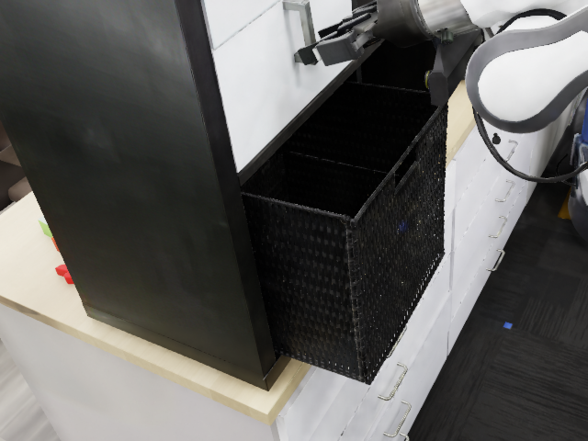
Along the viewing direction, how far away is the counter drawer at (x=498, y=192)? Round it.
=> 2.0 m
Looking at this photo, what's the depth of point (x=285, y=17)? Round it.
=> 0.9 m
Which lies at the greater depth: point (x=534, y=234) or point (x=52, y=325)?
=> point (x=534, y=234)
If you measured from the camera, how much farther would point (x=45, y=273) be than point (x=153, y=112)? Round it.
=> 0.6 m
For my depth test, please say which of point (x=327, y=4) and point (x=525, y=165) is the farther object.
=> point (x=525, y=165)
